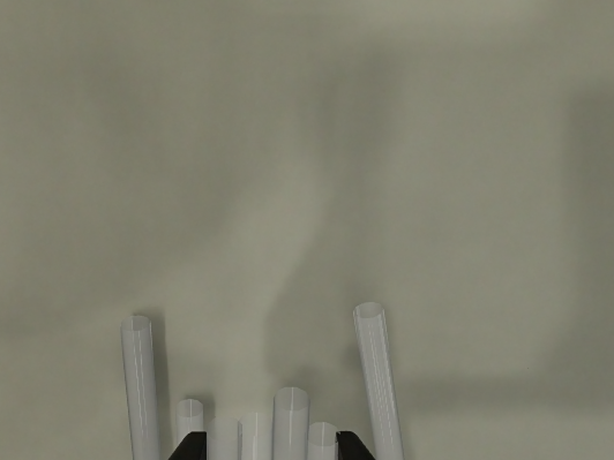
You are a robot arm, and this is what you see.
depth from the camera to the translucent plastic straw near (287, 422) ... 0.099 m
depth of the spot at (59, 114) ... 0.106 m
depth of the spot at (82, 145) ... 0.108 m
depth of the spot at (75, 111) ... 0.106 m
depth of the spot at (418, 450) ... 0.141 m
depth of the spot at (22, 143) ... 0.107 m
